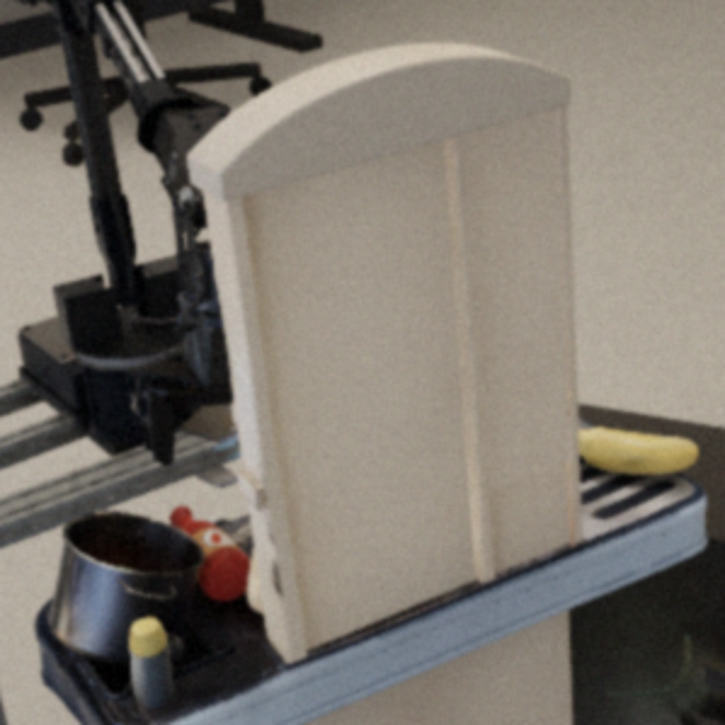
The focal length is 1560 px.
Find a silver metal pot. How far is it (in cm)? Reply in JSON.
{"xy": [105, 621], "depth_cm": 99.5}
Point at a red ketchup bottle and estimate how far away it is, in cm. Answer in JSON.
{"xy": [214, 571], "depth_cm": 102.9}
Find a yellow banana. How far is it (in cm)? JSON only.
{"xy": [629, 449], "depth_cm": 112.2}
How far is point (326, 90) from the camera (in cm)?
84.7
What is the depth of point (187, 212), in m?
0.95
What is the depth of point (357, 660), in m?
1.00
